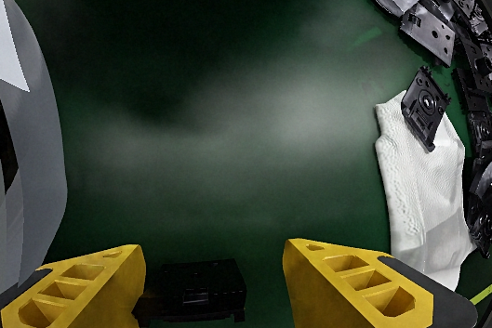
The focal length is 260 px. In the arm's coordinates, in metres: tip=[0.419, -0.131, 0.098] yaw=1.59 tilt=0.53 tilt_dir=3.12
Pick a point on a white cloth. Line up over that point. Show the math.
White cloth: pixel (432, 210)
Spot straight below the gripper: (210, 237)
Gap right in the image ≈ 0.140 m
Gap up in the image ≈ 0.001 m
Image right, in the arm's axes = (cos(yaw), sin(yaw)) = (cos(1.59), sin(1.59)) = (-0.019, 1.000)
Image up, in the arm's axes = (-sin(yaw), cos(yaw)) = (-1.000, -0.019)
Move = gap right × image right + gap up × image up = 0.140 × (-0.019, 1.000) + 0.001 × (-1.000, -0.019) = (-0.004, 0.140) m
Goal = tip + move = (0.419, -0.131) + (-0.004, 0.140) = (0.415, 0.009) m
Distance to move = √((-0.004)² + 0.140²) = 0.140 m
Lined up before moving (within 0.02 m)? 0.140 ≥ 0.02, so no
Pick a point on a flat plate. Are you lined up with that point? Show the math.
Flat plate: pixel (430, 24)
Spot straight below the gripper: (210, 237)
Gap right in the image ≈ 0.177 m
Gap up in the image ≈ 0.140 m
Image right, in the arm's axes = (cos(yaw), sin(yaw)) = (cos(1.59), sin(1.59)) = (-0.019, 1.000)
Image up, in the arm's axes = (-sin(yaw), cos(yaw)) = (-1.000, -0.019)
Move = gap right × image right + gap up × image up = 0.177 × (-0.019, 1.000) + 0.140 × (-1.000, -0.019) = (-0.143, 0.174) m
Goal = tip + move = (0.419, -0.131) + (-0.143, 0.174) = (0.276, 0.043) m
Distance to move = √((-0.143)² + 0.174²) = 0.225 m
Lined up (within 0.02 m)? 0.225 ≥ 0.02, so no
